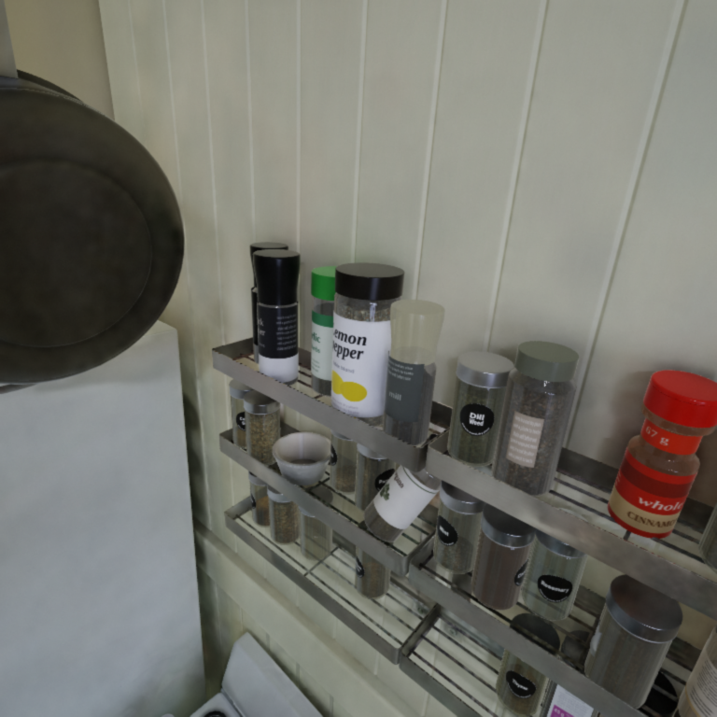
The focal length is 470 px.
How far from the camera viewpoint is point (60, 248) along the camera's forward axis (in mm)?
359

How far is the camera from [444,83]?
38.7 centimetres

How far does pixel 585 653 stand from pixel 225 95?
2.238 ft

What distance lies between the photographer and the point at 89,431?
24.64 inches

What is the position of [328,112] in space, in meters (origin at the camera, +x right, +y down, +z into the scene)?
(-0.031, -0.247, 0.472)

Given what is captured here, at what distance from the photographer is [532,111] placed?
350 mm

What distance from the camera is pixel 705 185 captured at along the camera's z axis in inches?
11.68

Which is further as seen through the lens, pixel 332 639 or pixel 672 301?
pixel 332 639

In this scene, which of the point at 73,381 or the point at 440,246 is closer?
the point at 440,246

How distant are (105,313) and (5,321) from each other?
0.074m

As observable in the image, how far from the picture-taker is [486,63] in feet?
1.187

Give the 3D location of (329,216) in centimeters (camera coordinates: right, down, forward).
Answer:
(-3.2, -15.4, 50.8)

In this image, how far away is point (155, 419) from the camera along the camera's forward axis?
0.697 meters

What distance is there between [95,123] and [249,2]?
0.269 metres

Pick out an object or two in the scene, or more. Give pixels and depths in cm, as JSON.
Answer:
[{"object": "small white dish", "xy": [289, 452], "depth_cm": 60.0}, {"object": "spice bottle", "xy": [527, 469], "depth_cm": 35.5}, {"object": "spice container", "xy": [414, 408], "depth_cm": 41.0}, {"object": "black pepper grinder", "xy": [282, 315], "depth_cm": 49.1}, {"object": "spice jar", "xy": [498, 583], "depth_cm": 40.2}, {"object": "red capped bottle", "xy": [648, 493], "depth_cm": 32.1}]

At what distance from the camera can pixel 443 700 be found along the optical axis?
0.464 metres

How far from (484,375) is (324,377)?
0.193 metres

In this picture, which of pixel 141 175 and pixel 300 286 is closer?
pixel 141 175
